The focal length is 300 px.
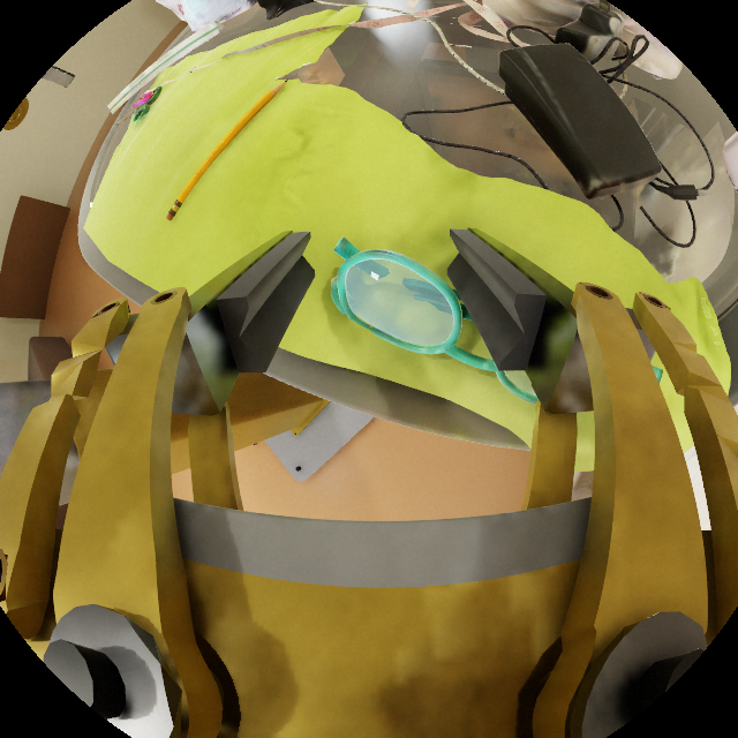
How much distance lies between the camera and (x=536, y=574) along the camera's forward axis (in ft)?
0.051

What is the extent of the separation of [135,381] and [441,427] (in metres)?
0.124

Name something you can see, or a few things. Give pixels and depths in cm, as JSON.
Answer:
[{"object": "yellow pencil", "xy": [276, 90], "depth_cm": 15.0}, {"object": "black power adapter", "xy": [602, 164], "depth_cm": 8.2}, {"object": "green eyeglasses", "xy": [367, 290], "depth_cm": 11.4}]

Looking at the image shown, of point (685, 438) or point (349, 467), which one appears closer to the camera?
point (685, 438)

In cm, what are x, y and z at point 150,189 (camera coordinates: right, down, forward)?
(-21.1, -17.3, 20.1)

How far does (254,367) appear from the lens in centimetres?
6.9

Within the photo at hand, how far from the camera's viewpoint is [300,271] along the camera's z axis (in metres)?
0.109

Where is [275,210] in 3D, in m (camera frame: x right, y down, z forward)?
(-0.055, -0.092, 0.154)

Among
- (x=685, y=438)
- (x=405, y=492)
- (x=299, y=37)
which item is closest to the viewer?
(x=685, y=438)

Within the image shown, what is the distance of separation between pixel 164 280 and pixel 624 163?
0.294 metres

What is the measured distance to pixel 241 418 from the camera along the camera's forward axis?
1.824 feet

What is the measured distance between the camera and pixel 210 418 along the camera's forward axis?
0.060 metres

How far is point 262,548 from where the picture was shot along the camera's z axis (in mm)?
18

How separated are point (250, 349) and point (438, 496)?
90.7 cm

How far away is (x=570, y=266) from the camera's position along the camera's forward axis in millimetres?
103

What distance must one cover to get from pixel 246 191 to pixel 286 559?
204 millimetres

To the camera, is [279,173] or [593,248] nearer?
[593,248]

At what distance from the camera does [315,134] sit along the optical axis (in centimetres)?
14.5
